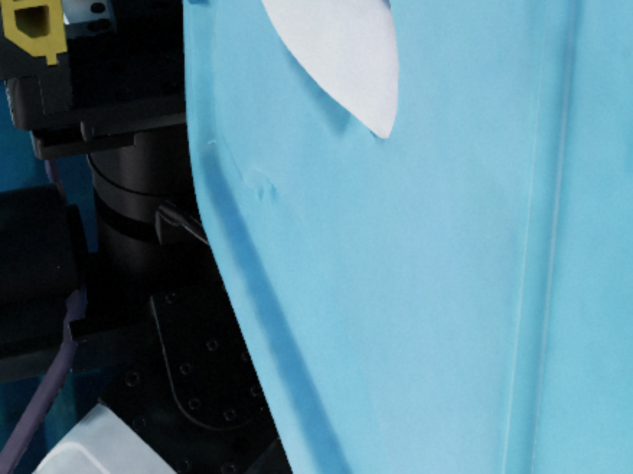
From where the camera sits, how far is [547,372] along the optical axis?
0.539ft

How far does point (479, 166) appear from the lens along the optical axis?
0.555 ft

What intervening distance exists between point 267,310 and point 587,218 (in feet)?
0.625

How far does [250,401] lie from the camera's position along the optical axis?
0.479 meters

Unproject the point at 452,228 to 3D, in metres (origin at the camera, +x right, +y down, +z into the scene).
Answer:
(0.019, -0.001, 0.183)

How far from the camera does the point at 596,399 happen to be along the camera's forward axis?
15.1cm

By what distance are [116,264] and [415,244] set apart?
335mm

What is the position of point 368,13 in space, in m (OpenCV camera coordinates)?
(0.008, -0.035, 0.206)

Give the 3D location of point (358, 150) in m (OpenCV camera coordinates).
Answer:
(0.007, -0.015, 0.228)

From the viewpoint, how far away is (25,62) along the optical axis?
421 millimetres

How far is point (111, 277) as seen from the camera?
53.1 centimetres

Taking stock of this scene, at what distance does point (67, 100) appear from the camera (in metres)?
0.431

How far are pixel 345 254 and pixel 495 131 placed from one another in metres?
0.085

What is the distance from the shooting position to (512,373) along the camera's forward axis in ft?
0.547

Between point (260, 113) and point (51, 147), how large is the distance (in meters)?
0.153

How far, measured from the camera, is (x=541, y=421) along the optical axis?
16.8 centimetres
